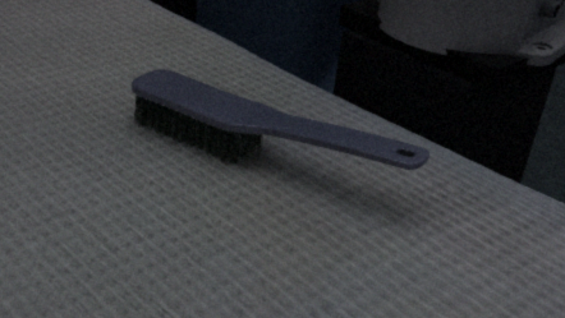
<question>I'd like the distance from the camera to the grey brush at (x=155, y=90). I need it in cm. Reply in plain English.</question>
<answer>52.2 centimetres.</answer>
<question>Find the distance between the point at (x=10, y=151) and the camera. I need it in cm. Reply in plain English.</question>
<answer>Roughly 49.5 centimetres.</answer>
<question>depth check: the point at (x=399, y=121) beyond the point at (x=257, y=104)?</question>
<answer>yes</answer>
